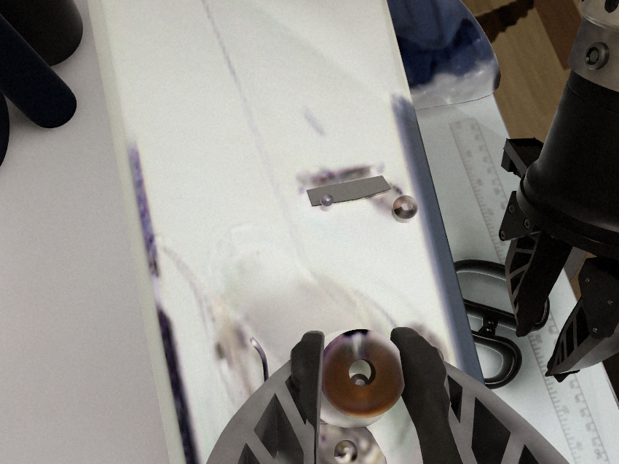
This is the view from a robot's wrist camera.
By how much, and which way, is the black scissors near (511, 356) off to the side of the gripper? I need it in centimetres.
right: 12.7
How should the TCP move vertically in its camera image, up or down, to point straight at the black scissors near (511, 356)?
down
